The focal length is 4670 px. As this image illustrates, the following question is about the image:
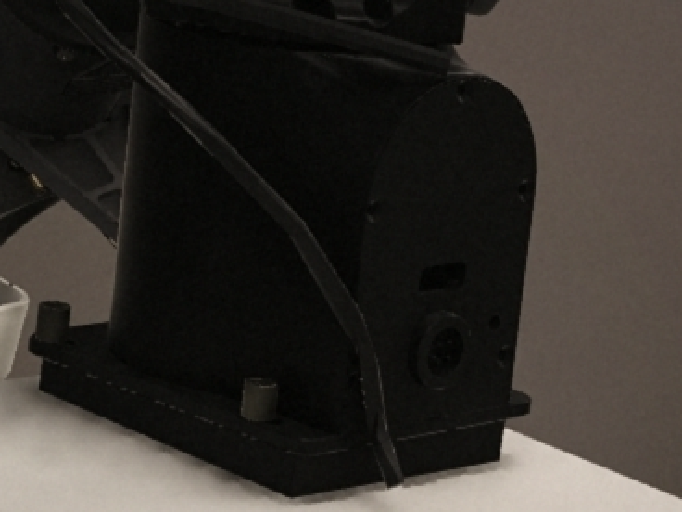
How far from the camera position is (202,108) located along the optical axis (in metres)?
1.065

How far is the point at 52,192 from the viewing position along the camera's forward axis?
1443 mm

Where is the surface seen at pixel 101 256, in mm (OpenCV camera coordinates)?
(-107, 0, 2078)

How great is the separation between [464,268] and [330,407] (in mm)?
47

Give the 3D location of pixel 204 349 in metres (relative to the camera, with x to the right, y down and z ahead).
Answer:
(-0.031, 0.022, 1.075)

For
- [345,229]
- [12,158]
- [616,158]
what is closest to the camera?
[345,229]

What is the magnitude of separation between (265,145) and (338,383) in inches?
2.22

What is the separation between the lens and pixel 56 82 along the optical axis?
4.614 ft

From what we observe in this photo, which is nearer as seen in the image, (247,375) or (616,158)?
(247,375)

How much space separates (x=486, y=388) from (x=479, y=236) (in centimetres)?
3.9

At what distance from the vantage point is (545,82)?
2.261 metres

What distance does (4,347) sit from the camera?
4.907 feet

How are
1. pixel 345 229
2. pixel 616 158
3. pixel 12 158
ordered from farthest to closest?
pixel 616 158 > pixel 12 158 > pixel 345 229

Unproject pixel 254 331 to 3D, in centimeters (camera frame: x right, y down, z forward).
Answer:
(-2.0, 1.7, 106.7)

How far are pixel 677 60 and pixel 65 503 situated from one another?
132.7 cm

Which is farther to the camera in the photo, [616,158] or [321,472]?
[616,158]

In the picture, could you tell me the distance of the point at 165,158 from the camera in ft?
3.522

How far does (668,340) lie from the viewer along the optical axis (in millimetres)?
2381

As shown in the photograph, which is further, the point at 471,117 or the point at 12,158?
the point at 12,158

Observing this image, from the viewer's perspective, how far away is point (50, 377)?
1.107 meters

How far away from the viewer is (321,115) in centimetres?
105.1

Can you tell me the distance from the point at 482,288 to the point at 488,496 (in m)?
0.048

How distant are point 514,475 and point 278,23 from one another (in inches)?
5.03
